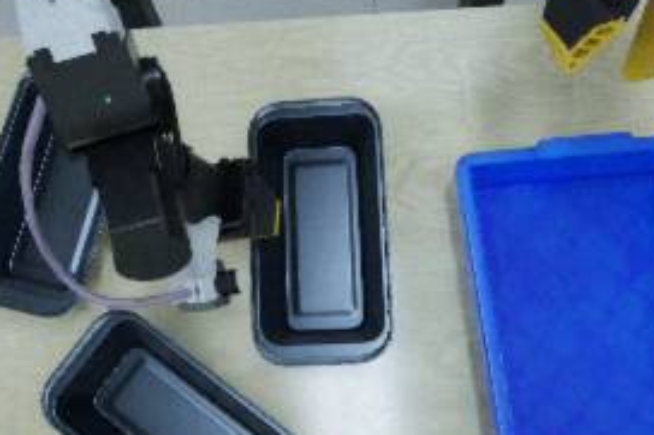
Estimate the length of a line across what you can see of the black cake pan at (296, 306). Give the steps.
Real size ≈ 25.6 cm
Opposite edges: (309, 98), (324, 365)
Size in pixels = sqrt((324 - 309)^2 + (365 - 98)^2) = 267 px
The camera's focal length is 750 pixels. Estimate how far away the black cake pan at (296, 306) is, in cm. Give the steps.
Distance = focal length * real size / size in pixels = 750 * 25.6 / 267 = 71.9 cm
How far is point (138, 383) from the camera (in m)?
0.761
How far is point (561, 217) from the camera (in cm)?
78.3
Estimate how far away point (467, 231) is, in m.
0.696
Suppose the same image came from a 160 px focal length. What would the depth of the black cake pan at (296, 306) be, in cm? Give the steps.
Distance = focal length * real size / size in pixels = 160 * 25.6 / 267 = 15.3 cm
